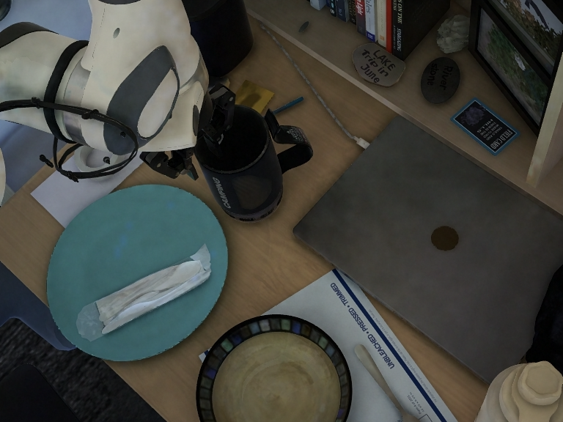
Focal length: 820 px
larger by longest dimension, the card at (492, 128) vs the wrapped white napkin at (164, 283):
The wrapped white napkin
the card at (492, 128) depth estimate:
1.205 m
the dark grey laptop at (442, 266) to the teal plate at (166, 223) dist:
0.410 m
